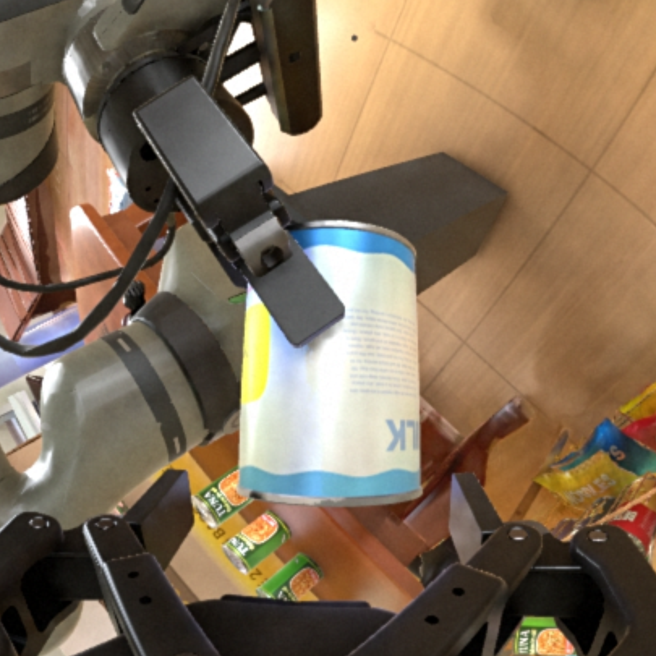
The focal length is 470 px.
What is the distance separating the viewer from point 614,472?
1.768 feet

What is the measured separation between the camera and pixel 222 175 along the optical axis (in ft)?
0.460

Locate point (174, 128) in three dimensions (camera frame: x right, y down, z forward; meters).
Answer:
(-0.054, -0.068, 0.145)

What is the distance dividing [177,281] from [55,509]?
20.3 centimetres

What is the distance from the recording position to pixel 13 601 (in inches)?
2.92

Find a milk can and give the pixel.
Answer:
(363, 430)

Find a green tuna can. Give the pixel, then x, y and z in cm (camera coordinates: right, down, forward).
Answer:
[292,583], at (-5.2, 36.0, 59.1)

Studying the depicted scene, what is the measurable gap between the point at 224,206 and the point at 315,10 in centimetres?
13.4

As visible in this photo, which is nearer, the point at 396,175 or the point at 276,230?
the point at 276,230

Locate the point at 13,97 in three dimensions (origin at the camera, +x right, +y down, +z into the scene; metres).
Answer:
(-0.195, -0.135, 0.217)

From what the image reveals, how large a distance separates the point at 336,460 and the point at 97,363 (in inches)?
8.44

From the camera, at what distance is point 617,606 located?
0.216 feet

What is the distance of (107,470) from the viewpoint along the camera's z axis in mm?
274

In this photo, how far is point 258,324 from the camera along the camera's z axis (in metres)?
0.173

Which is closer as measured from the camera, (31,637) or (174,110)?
(31,637)

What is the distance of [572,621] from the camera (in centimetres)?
8.7

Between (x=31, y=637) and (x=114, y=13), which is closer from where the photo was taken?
(x=31, y=637)

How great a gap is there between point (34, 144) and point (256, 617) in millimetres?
321

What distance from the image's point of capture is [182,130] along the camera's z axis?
0.145m
